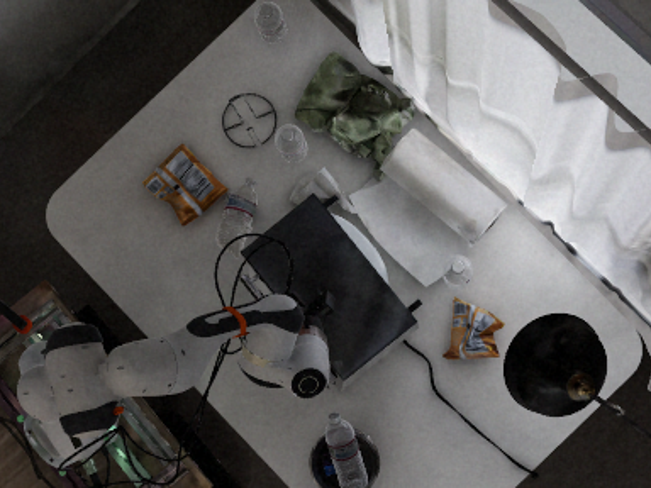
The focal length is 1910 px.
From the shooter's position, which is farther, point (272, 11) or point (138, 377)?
point (272, 11)

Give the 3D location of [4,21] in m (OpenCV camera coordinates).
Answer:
(-0.764, -0.531, 4.521)

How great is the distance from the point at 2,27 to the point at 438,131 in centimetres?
108.7

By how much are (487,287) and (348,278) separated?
1.195 feet

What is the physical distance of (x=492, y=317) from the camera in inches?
165.42

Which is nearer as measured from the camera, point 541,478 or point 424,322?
point 424,322

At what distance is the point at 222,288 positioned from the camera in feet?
14.10

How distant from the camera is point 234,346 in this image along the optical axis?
4.28 m

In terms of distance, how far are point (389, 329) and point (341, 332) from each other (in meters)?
0.10

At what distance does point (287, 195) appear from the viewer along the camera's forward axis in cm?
431.2

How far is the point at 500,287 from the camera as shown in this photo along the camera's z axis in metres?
4.26

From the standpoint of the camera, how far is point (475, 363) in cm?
424.1

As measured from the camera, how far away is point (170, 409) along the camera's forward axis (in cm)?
487.8

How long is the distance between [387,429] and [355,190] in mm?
542

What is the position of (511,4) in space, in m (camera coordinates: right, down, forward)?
(0.263, -0.340, 2.709)

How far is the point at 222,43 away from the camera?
4363 millimetres

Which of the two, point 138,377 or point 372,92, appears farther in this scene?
point 372,92
